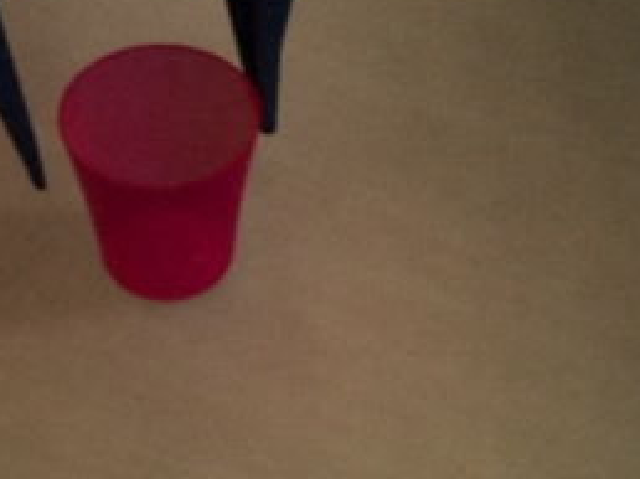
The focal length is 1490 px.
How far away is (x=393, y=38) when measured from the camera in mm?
723

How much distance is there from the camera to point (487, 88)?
2.309 ft

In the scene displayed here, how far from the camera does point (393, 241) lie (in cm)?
64.0

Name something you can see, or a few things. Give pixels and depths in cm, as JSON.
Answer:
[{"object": "pink plastic cup", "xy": [162, 137], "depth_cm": 62.1}]

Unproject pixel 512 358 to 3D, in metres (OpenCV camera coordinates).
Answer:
(0.077, 0.048, 0.602)

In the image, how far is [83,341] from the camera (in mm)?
598

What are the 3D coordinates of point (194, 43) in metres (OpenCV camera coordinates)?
(-0.060, -0.092, 0.715)

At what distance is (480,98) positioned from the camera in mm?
699

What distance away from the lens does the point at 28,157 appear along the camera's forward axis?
0.553 meters

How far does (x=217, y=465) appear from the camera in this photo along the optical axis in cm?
56.3

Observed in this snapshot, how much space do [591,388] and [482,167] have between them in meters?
0.124

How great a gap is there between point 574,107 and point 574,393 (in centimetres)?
16.1

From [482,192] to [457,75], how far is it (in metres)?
0.074

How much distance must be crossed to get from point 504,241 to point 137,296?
15.8cm

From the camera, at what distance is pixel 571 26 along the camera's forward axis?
734mm
